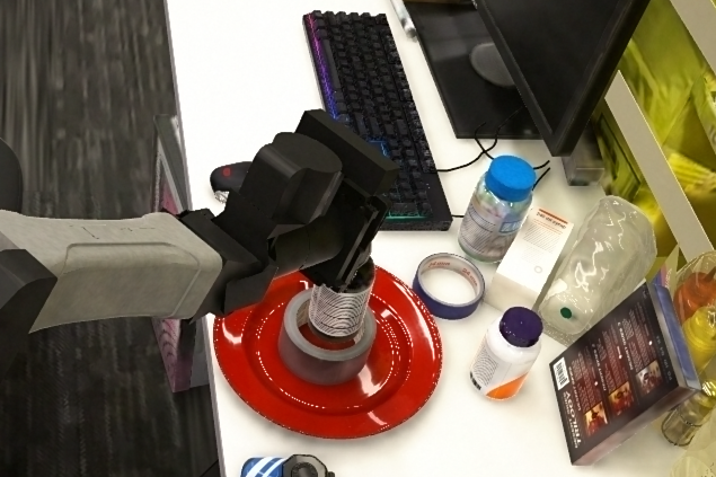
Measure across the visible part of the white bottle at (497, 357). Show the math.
Real size ≈ 6.1 cm
Endpoints: (479, 348), (527, 373)
Size in the image = √((527 − 479)² + (373 − 348)²) = 54 px
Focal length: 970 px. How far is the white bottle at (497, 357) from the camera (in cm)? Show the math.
Distance from the camera = focal length × real size ÷ size in the image = 970 × 6.1 ÷ 54 = 109.6 cm
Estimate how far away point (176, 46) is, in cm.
137.5
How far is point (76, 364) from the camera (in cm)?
184.5
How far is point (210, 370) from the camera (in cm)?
105.7
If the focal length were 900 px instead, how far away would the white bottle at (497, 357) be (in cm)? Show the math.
Distance from the camera = focal length × real size ÷ size in the image = 900 × 6.1 ÷ 54 = 101.7 cm
